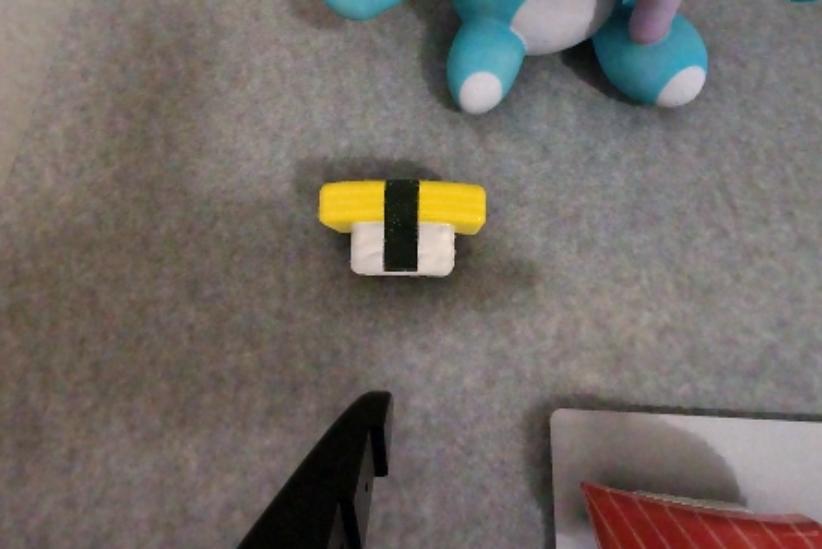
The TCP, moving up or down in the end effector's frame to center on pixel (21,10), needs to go 0.064 m up.
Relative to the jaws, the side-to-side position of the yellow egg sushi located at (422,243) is 0.013 m to the left.
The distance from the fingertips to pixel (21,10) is 0.223 m.
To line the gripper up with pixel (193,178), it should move 0.090 m to the left and 0.013 m up.
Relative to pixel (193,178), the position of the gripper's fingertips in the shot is lower.
